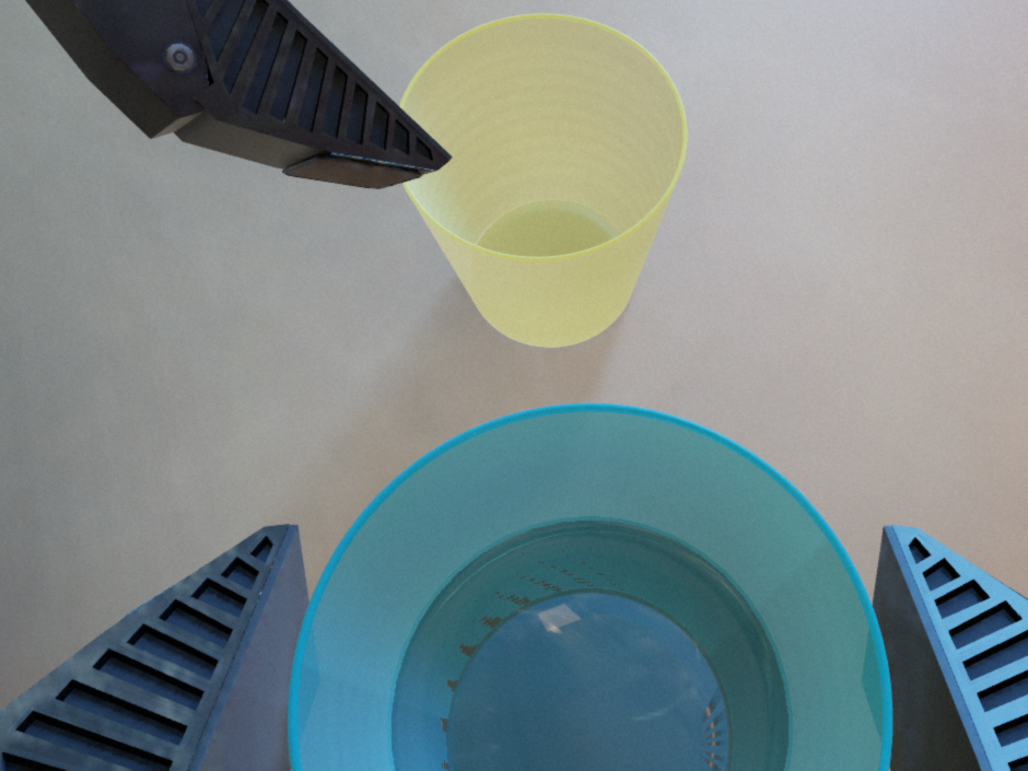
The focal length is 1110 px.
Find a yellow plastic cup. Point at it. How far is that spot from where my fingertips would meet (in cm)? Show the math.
Where the fingertips would meet: pixel (590, 559), depth ≈ 16.0 cm
Yellow plastic cup: pixel (513, 90), depth ≈ 32.7 cm
Ahead = object depth - fingertip depth = 32.7 - 16.0 = 16.7 cm
Right of the fingertips ≈ -2.3 cm
Down from the fingertips ≈ -10.4 cm
Straight-line distance = √(ahead² + right² + down²) = √(16.7² + (-2.3)² + (-10.4)²) = 19.8 cm
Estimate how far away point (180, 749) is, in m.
0.11
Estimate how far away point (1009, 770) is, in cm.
11.0
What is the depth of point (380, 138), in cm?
20.8
